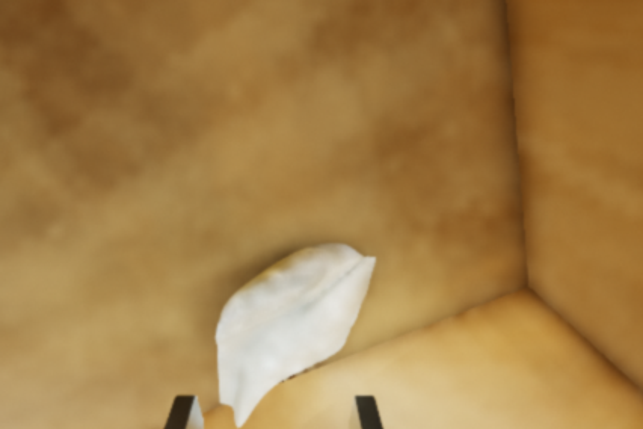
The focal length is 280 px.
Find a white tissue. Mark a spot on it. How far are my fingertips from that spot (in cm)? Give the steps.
Where the fingertips would meet: at (276, 397), depth ≈ 11.1 cm
White tissue: at (295, 334), depth ≈ 12.3 cm
Ahead = object depth - fingertip depth = 12.3 - 11.1 = 1.2 cm
Right of the fingertips ≈ 0.8 cm
Down from the fingertips ≈ -2.1 cm
Total distance = √(ahead² + right² + down²) = √(1.2² + 0.8² + (-2.1)²) = 2.5 cm
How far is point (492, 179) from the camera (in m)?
0.118
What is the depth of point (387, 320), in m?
0.158
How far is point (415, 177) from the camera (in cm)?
11.5
